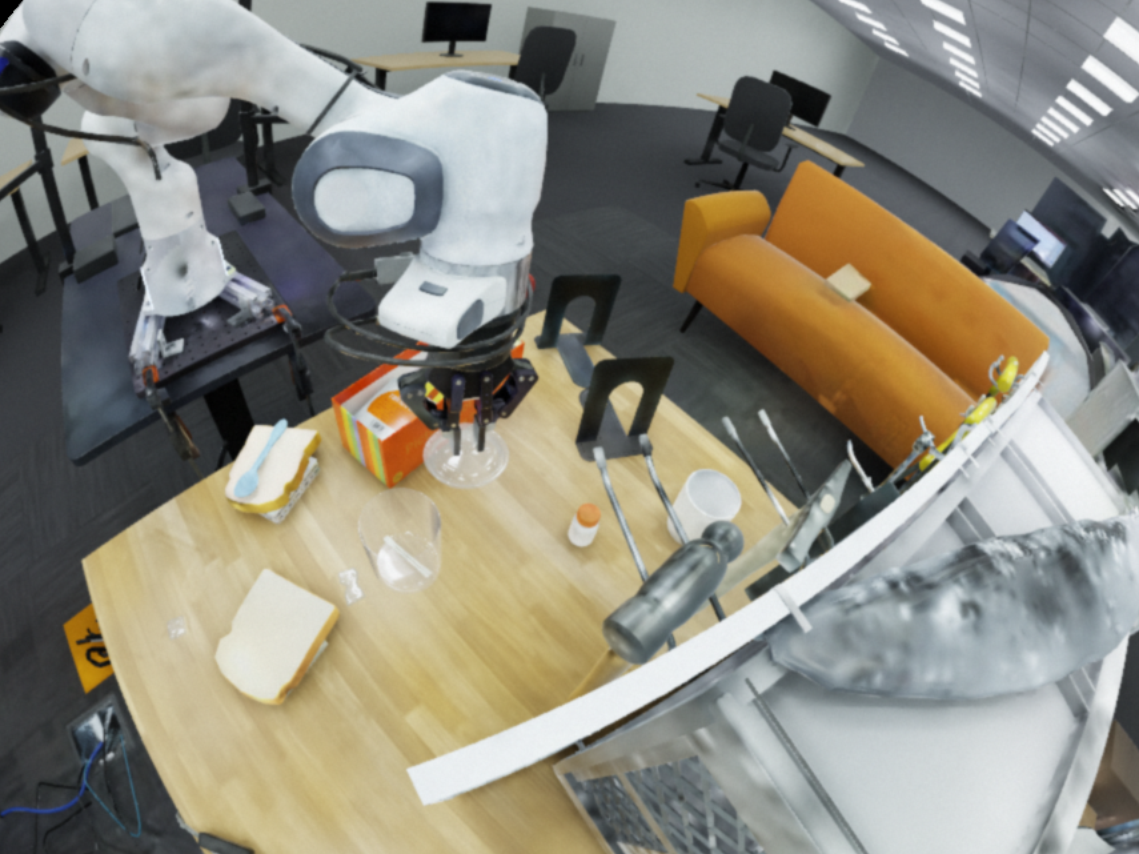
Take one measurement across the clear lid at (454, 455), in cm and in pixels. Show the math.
Real size ≈ 9.2 cm
Endpoints: (423, 455), (508, 455)
Apparent size = 508 - 423 = 85 px
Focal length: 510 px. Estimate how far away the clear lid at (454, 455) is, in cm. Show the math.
Distance = focal length · real size / apparent size = 510 · 9.2 / 85 = 55.2 cm
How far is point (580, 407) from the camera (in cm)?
79.0
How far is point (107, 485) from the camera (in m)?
1.19
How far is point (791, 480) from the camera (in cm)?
185.3
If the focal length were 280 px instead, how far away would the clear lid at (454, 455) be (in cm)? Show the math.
Distance = focal length · real size / apparent size = 280 · 9.2 / 85 = 30.3 cm
